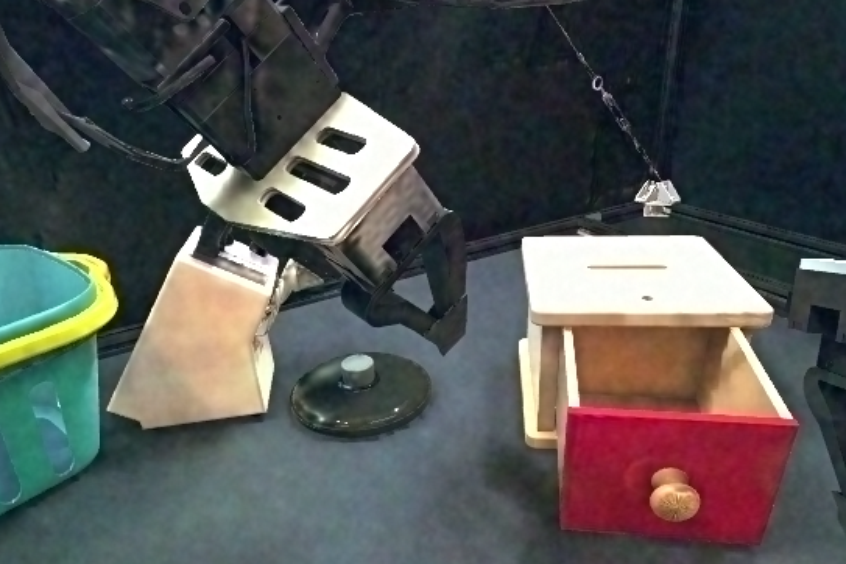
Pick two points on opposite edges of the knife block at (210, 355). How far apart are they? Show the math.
Real span ≈ 14.1 cm
Edge pixels: (180, 423), (257, 254)
Span in the image = √((257 − 180)² + (423 − 254)²) = 186 px
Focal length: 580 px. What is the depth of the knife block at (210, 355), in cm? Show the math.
Distance from the camera = focal length × real span ÷ span in the image = 580 × 14.1 ÷ 186 = 44.0 cm
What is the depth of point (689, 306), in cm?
36.5
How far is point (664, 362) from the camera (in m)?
0.420
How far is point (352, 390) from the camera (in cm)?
45.5
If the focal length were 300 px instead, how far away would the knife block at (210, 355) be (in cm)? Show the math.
Distance from the camera = focal length × real span ÷ span in the image = 300 × 14.1 ÷ 186 = 22.7 cm
